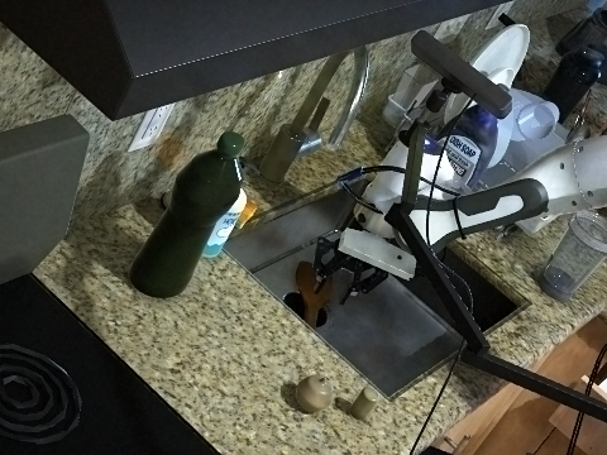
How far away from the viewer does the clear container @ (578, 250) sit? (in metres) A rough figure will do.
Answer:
around 2.8 metres
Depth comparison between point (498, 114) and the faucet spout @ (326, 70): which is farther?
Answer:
the faucet spout @ (326, 70)
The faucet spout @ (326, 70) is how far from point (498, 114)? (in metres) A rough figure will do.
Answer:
around 0.5 metres
